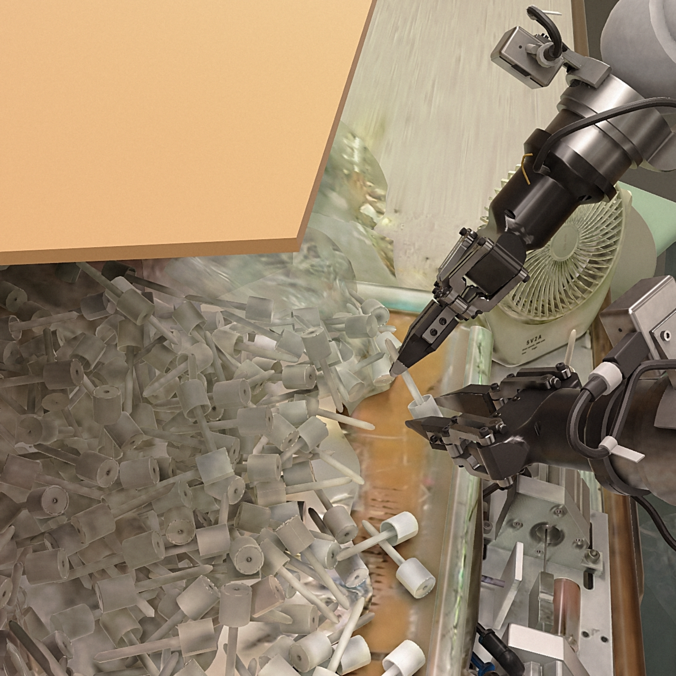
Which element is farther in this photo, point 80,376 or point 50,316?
point 50,316

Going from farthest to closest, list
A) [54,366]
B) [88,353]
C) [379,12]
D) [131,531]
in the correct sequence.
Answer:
[379,12] > [88,353] > [54,366] > [131,531]

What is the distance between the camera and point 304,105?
381 millimetres

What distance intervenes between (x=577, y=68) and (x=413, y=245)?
57.3 cm

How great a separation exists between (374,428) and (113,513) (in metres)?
0.259

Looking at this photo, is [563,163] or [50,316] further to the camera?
[50,316]

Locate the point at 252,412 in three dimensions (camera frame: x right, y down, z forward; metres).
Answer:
(-0.059, 0.051, 0.740)

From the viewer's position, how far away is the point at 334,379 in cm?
86.5

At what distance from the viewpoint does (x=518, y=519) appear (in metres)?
0.857

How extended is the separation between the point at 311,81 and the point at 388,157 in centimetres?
106.9

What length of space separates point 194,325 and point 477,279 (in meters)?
0.243

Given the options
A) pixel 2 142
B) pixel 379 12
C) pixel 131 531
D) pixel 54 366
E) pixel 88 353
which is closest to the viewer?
pixel 2 142

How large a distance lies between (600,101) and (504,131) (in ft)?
2.719

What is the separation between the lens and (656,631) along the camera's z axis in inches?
66.69

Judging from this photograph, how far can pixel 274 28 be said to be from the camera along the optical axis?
445mm

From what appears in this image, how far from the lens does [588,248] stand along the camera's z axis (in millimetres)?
1084

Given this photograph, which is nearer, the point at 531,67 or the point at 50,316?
the point at 531,67

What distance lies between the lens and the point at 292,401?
0.847 meters

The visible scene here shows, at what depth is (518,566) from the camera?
2.590 ft

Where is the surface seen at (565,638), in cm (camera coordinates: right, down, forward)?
(17.0, 22.4, 79.7)

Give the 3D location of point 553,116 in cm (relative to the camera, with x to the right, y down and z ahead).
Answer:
(31.6, -32.3, 156.3)

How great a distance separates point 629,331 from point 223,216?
0.287 meters

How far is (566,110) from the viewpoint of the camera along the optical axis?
0.732m
